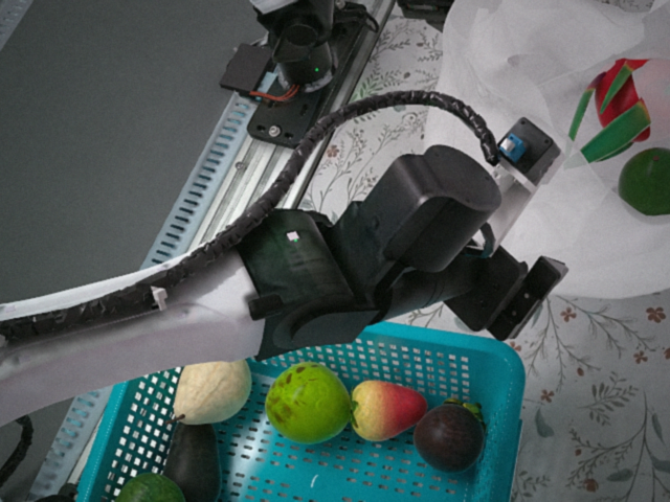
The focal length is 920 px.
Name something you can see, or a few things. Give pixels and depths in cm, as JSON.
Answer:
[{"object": "dark purple mangosteen", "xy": [464, 425], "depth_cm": 79.6}, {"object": "light green guava", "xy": [305, 406], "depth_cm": 81.2}, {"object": "red yellow fruit", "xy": [388, 409], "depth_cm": 82.1}, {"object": "red dragon fruit", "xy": [631, 128], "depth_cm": 86.5}]

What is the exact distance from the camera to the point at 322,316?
54.1cm

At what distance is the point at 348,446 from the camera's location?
860 mm

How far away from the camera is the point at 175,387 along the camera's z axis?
0.88 m

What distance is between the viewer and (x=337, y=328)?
563 mm

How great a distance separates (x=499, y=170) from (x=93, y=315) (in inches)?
11.62

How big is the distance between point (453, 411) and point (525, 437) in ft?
0.26

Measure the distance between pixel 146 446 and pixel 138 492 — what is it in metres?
0.07

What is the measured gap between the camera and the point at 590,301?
880 mm

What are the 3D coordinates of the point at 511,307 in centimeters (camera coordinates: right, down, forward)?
(13.0, 4.2, 67.5)

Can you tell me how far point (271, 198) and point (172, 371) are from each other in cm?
36.3

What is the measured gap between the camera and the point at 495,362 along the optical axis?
0.77 m

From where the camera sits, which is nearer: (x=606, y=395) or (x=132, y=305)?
(x=132, y=305)

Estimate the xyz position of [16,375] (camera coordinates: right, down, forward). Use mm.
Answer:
(-167, 65, 477)

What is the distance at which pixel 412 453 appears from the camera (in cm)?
84.6

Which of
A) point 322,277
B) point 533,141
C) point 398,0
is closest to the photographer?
point 322,277

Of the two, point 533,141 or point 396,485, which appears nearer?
point 533,141

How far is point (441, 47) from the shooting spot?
1.04m
